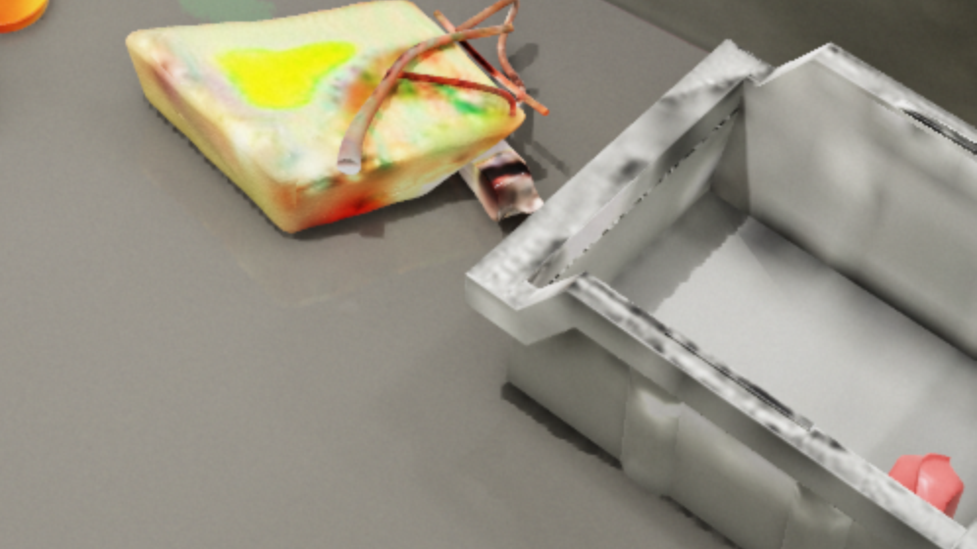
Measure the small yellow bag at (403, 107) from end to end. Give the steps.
Real size ≈ 24.0 cm
Edges: (185, 135), (525, 92)
Apparent size = √((525 − 185)² + (135 − 92)²) = 343 px
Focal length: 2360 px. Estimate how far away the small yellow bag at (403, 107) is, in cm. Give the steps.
Distance = focal length × real size / apparent size = 2360 × 24.0 / 343 = 165.1 cm
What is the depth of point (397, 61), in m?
1.63
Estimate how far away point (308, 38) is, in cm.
165.3
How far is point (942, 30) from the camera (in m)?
3.02
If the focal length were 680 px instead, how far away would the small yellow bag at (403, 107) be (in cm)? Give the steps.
Distance = focal length × real size / apparent size = 680 × 24.0 / 343 = 47.6 cm
